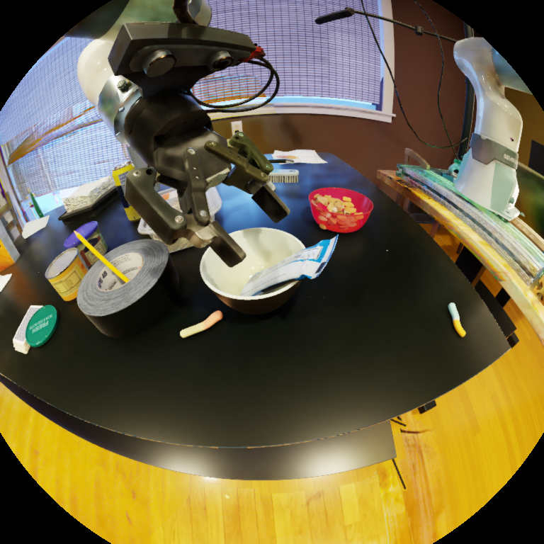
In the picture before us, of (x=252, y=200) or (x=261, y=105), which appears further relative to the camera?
(x=252, y=200)

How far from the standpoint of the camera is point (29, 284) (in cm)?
31.2

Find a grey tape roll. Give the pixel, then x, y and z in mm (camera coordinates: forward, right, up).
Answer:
(132, 316), at (213, -162, -52)

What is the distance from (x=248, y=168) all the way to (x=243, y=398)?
0.216 m

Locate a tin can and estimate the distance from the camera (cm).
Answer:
(59,273), 23.5 cm

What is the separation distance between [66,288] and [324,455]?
22.66 inches

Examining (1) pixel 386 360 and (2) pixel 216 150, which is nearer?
(2) pixel 216 150

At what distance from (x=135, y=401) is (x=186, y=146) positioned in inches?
9.97

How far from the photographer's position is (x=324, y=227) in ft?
1.196

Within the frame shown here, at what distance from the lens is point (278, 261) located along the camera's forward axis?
10.78 inches

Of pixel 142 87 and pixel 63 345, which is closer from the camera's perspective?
pixel 142 87

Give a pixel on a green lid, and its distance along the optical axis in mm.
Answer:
[45,325], 218 mm

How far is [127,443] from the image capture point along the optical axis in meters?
0.316

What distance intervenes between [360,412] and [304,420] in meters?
0.053

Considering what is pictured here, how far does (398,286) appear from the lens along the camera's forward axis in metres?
0.269

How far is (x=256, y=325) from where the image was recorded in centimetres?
24.0

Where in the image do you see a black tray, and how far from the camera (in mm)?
(103, 199), 559 mm

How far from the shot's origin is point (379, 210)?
434mm

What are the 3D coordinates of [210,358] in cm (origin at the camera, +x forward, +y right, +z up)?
(21.0, -6.4, -9.1)

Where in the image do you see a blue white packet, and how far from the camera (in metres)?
(293, 266), 0.187 metres

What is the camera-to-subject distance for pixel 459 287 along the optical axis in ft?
0.837

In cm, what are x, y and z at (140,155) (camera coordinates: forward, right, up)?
(14.8, -11.5, 10.2)

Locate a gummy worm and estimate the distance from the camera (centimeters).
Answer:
(206, 325), 23.3 centimeters
